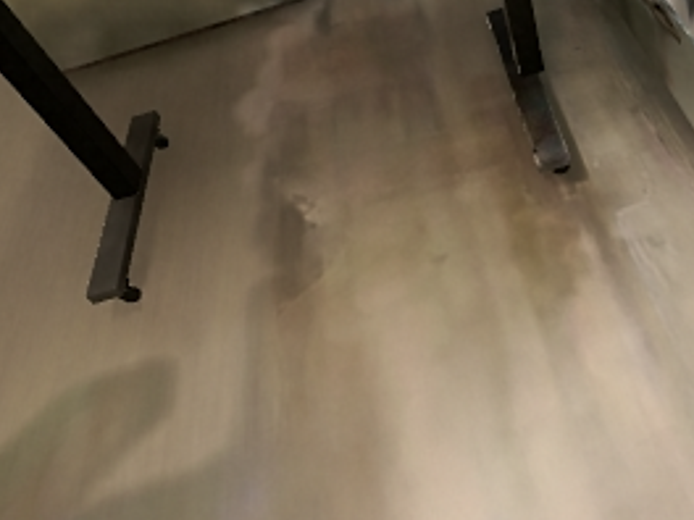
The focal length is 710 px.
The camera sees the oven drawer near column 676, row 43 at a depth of 1.22 m.
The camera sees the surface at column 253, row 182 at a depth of 1.77 m.
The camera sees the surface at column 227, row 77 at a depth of 2.12 m.
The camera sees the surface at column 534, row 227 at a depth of 1.36 m.
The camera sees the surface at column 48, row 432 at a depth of 1.50 m.
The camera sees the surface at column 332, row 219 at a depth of 1.59 m.
